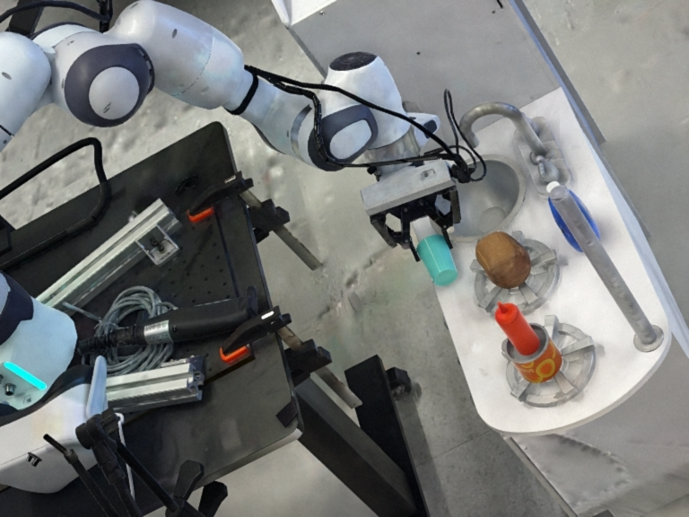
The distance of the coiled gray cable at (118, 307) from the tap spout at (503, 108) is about 0.64 m.
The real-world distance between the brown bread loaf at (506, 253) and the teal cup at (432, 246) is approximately 0.17 m.
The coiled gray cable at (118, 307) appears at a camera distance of 2.47 m.
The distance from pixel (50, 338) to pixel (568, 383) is 0.72 m.
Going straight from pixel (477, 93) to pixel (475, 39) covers 0.11 m.
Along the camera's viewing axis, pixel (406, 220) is 2.65 m out.
